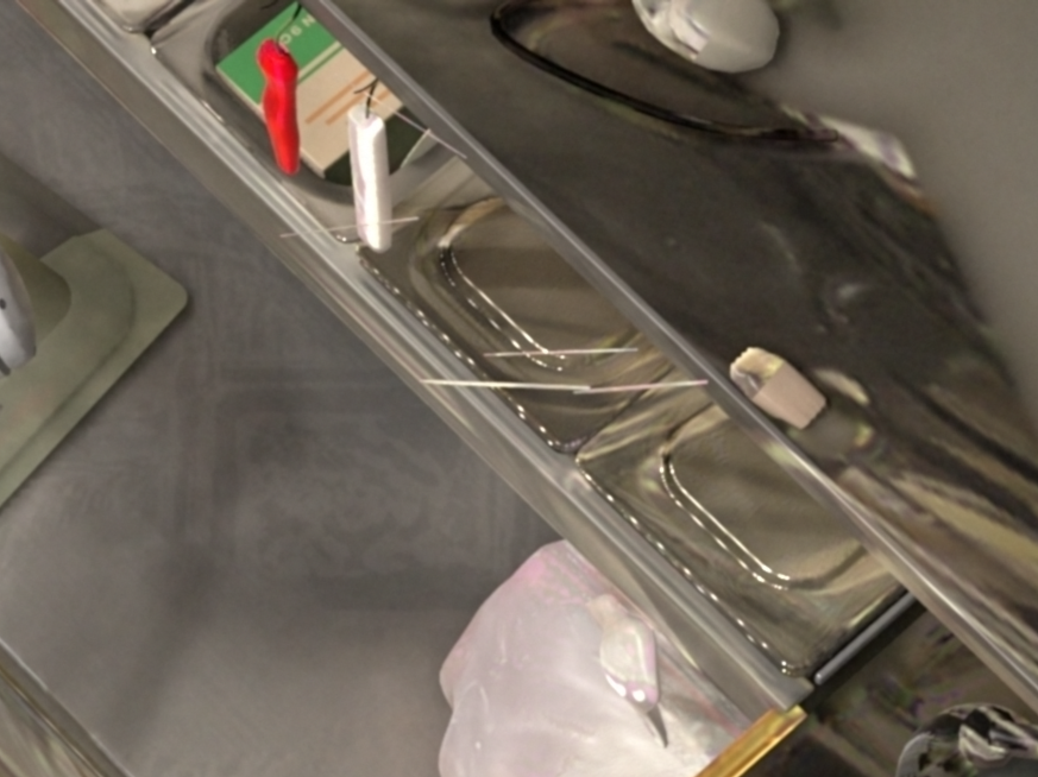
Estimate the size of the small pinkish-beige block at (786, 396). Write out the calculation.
Real span ≈ 4.3 cm
Edge pixels: (742, 356), (812, 419)
Span in the image = √((812 − 742)² + (419 − 356)²) = 94 px
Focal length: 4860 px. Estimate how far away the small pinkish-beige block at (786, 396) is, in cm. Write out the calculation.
Depth = focal length × real span ÷ span in the image = 4860 × 4.3 ÷ 94 = 222.3 cm
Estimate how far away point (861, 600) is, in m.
2.48
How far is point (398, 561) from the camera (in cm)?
276.8
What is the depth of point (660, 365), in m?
2.54
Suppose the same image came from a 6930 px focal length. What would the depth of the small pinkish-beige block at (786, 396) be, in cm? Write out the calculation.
Depth = focal length × real span ÷ span in the image = 6930 × 4.3 ÷ 94 = 317.0 cm
